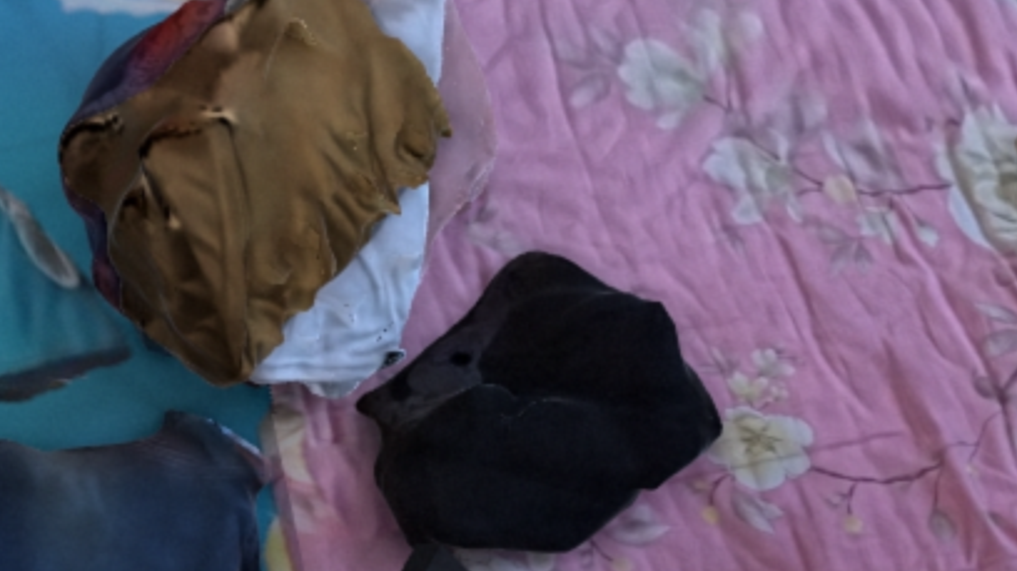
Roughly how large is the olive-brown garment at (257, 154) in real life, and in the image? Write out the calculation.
Physical span ≈ 27.4 cm
Edges: (119, 292), (381, 31)
Span in the image = √((381 − 119)² + (292 − 31)²) = 370 px
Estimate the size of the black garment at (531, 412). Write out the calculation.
Physical span ≈ 27.3 cm
Edges: (394, 514), (667, 312)
Span in the image = √((667 − 394)² + (514 − 312)²) = 340 px
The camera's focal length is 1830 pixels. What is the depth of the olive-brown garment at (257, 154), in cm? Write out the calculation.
Depth = focal length × physical span / span in the image = 1830 × 27.4 / 370 = 135.5 cm
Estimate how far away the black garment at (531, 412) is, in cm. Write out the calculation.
Depth = focal length × physical span / span in the image = 1830 × 27.3 / 340 = 146.9 cm
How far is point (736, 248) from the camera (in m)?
1.553
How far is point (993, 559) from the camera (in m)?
1.423
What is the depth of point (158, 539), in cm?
135.9
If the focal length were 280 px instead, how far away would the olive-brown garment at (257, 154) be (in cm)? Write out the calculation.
Depth = focal length × physical span / span in the image = 280 × 27.4 / 370 = 20.7 cm
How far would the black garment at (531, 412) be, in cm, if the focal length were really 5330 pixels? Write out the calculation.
Depth = focal length × physical span / span in the image = 5330 × 27.3 / 340 = 428.0 cm
